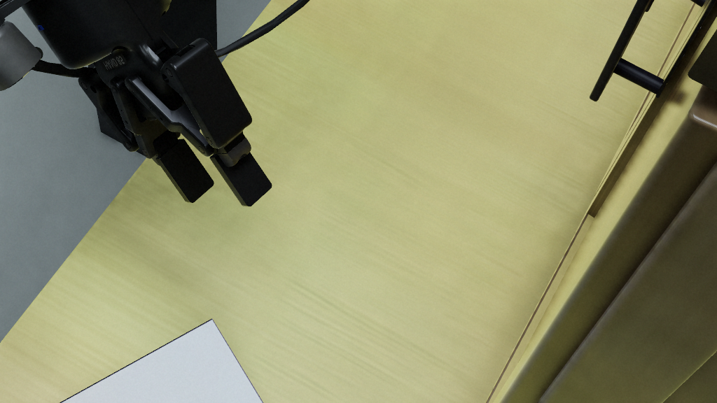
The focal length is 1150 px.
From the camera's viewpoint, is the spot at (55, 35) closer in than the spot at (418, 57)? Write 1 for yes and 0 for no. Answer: 1
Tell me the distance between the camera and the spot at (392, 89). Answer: Estimated at 961 millimeters.
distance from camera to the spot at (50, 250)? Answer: Maybe 1663 millimeters.
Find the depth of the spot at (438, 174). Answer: 926 millimeters from the camera.
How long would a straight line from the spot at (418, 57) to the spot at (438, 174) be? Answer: Best guess: 115 millimeters.
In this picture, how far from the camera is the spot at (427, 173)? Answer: That's 926 millimeters.
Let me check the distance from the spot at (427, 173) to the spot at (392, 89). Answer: Estimated: 83 millimeters.
